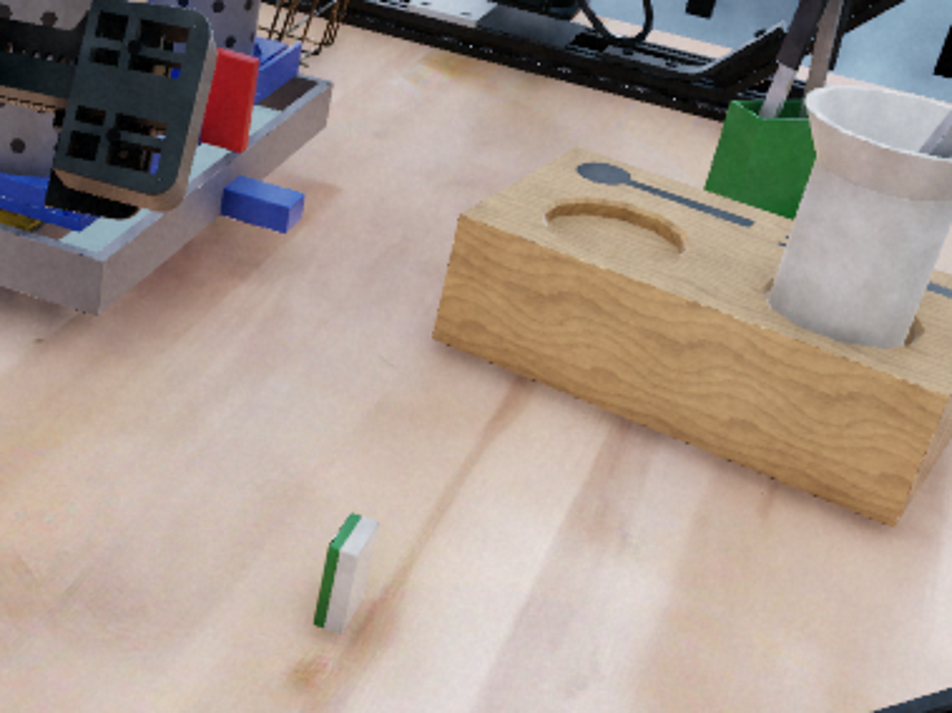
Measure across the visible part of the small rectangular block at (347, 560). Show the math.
Physical span ≈ 4.1 cm
Opposite edges: (332, 632), (358, 515)
Span in pixels = √((358 − 332)² + (632 − 515)²) = 120 px
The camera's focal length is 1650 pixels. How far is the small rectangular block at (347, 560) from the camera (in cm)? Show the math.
Depth = focal length × physical span ÷ span in pixels = 1650 × 4.1 ÷ 120 = 56.4 cm
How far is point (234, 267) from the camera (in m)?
0.800
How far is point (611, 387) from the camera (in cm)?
71.6
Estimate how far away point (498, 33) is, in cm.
111.8
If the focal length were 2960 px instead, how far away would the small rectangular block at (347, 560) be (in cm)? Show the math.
Depth = focal length × physical span ÷ span in pixels = 2960 × 4.1 ÷ 120 = 101.1 cm
